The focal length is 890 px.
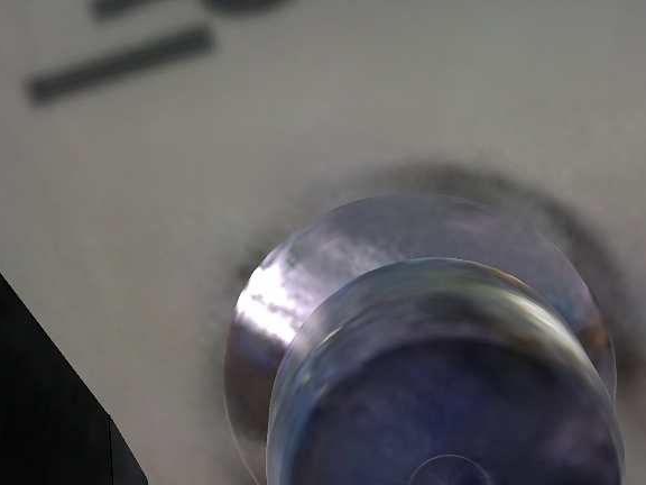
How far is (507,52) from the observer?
0.12 m

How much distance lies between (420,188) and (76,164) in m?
0.05

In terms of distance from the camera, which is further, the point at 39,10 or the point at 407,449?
the point at 39,10

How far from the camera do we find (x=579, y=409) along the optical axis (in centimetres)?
9.8

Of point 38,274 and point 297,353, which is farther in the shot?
point 38,274

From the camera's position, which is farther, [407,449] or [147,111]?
[147,111]

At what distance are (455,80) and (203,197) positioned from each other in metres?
0.04

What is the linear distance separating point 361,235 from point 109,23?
0.05 metres

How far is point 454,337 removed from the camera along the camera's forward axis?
98mm

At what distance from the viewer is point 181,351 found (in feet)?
0.44

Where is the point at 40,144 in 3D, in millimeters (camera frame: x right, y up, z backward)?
(-41, 14, -129)

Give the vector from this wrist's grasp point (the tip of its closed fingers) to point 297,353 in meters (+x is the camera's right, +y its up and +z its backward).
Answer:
(-0.013, 0.009, -0.019)

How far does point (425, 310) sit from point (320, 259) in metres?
0.03

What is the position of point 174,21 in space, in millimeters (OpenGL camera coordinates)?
(-21, 31, -125)

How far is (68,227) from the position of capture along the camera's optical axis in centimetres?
13.1

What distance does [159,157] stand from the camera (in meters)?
0.13

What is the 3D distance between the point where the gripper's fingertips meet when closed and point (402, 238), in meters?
0.04

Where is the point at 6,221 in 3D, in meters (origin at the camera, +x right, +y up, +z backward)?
(-0.047, 0.003, -0.132)

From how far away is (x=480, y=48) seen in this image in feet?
0.41

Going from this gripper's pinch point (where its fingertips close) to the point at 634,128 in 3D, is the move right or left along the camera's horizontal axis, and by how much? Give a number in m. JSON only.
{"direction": "right", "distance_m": 0.034}

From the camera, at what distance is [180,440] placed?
138 mm

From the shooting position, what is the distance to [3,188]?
0.13 metres

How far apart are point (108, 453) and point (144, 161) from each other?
0.06 metres
